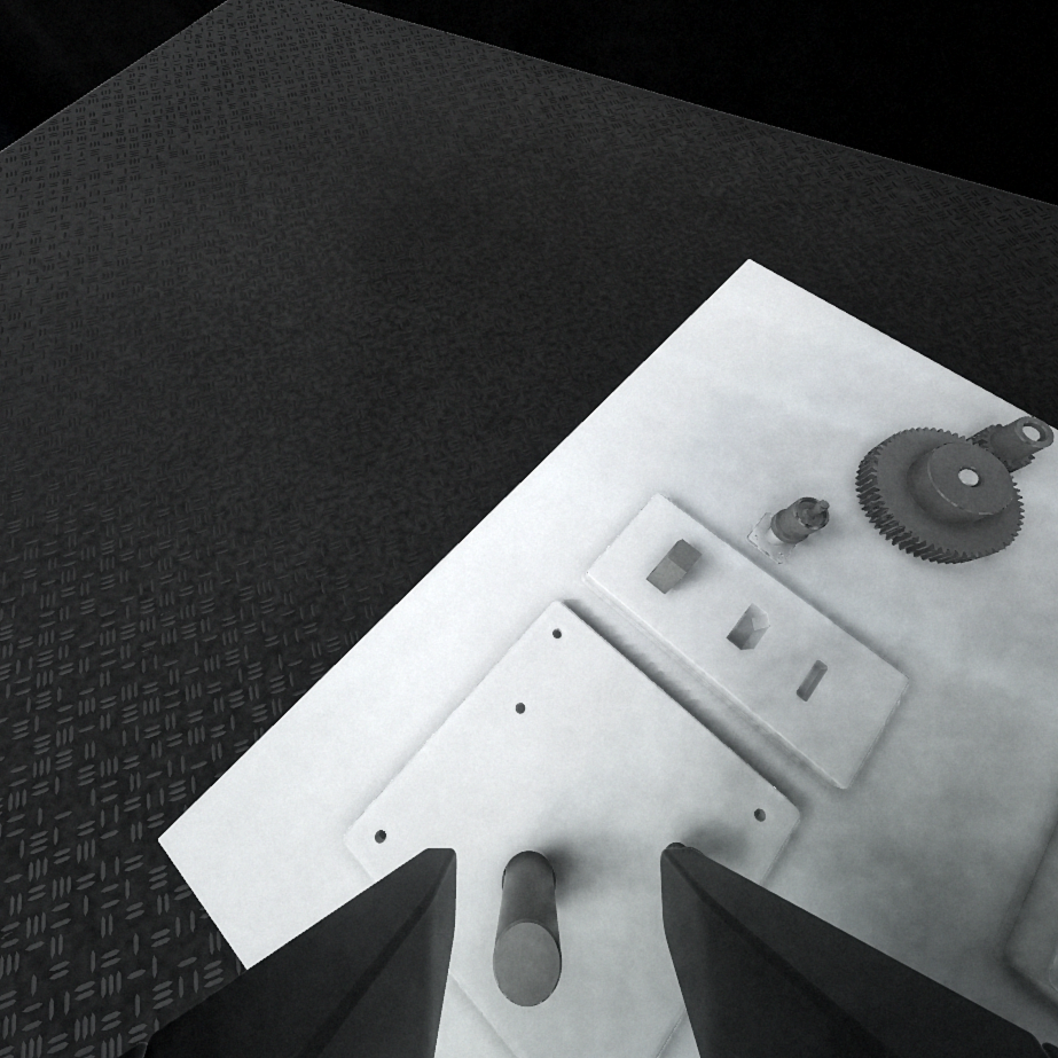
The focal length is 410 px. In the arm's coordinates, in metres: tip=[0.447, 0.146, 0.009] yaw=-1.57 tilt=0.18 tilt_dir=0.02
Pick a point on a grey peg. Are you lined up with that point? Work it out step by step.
Grey peg: at (518, 966)
Spot straight below the gripper: (542, 769)
Offset right in the picture ≈ -0.007 m
Offset up in the picture ≈ -0.034 m
Picture right, in the arm's axes = (cos(yaw), sin(yaw)) = (cos(-1.57), sin(-1.57)) = (0.001, -1.000)
Picture up, in the arm's axes = (-sin(yaw), cos(yaw)) = (1.000, 0.001)
Move = offset right × picture right + offset up × picture up = -0.007 × (0.001, -1.000) + (-0.034) × (1.000, 0.001) = (-0.034, 0.007) m
Target = tip + move = (0.447, 0.146) + (-0.034, 0.007) = (0.413, 0.153) m
Length of the move = √((-0.034)² + 0.007²) = 0.035 m
Lined up (within 0.02 m)? 0.035 ≥ 0.02, so no
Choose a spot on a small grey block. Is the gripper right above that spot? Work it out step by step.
Small grey block: at (686, 555)
Spot straight below the gripper: (542, 769)
Offset right in the picture ≈ 0.053 m
Offset up in the picture ≈ 0.073 m
Picture right, in the arm's axes = (cos(yaw), sin(yaw)) = (cos(-1.57), sin(-1.57)) = (0.001, -1.000)
Picture up, in the arm's axes = (-sin(yaw), cos(yaw)) = (1.000, 0.001)
Move = offset right × picture right + offset up × picture up = 0.053 × (0.001, -1.000) + 0.073 × (1.000, 0.001) = (0.073, -0.053) m
Target = tip + move = (0.447, 0.146) + (0.073, -0.053) = (0.520, 0.093) m
Length of the move = √(0.073² + (-0.053)²) = 0.090 m
Lined up (within 0.02 m)? 0.090 ≥ 0.02, so no
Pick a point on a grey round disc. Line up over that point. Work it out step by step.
Grey round disc: at (927, 465)
Spot straight below the gripper: (542, 769)
Offset right in the picture ≈ 0.160 m
Offset up in the picture ≈ 0.113 m
Picture right, in the arm's axes = (cos(yaw), sin(yaw)) = (cos(-1.57), sin(-1.57)) = (0.001, -1.000)
Picture up, in the arm's axes = (-sin(yaw), cos(yaw)) = (1.000, 0.001)
Move = offset right × picture right + offset up × picture up = 0.160 × (0.001, -1.000) + 0.113 × (1.000, 0.001) = (0.113, -0.160) m
Target = tip + move = (0.447, 0.146) + (0.113, -0.160) = (0.560, -0.014) m
Length of the move = √(0.113² + (-0.160)²) = 0.196 m
Lined up to begin with (within 0.02 m)? 0.196 ≥ 0.02, so no
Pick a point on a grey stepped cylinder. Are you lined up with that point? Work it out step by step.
Grey stepped cylinder: at (799, 516)
Spot straight below the gripper: (542, 769)
Offset right in the picture ≈ 0.098 m
Offset up in the picture ≈ 0.089 m
Picture right, in the arm's axes = (cos(yaw), sin(yaw)) = (cos(-1.57), sin(-1.57)) = (0.001, -1.000)
Picture up, in the arm's axes = (-sin(yaw), cos(yaw)) = (1.000, 0.001)
Move = offset right × picture right + offset up × picture up = 0.098 × (0.001, -1.000) + 0.089 × (1.000, 0.001) = (0.089, -0.098) m
Target = tip + move = (0.447, 0.146) + (0.089, -0.098) = (0.536, 0.048) m
Length of the move = √(0.089² + (-0.098)²) = 0.132 m
Lined up (within 0.02 m)? 0.132 ≥ 0.02, so no
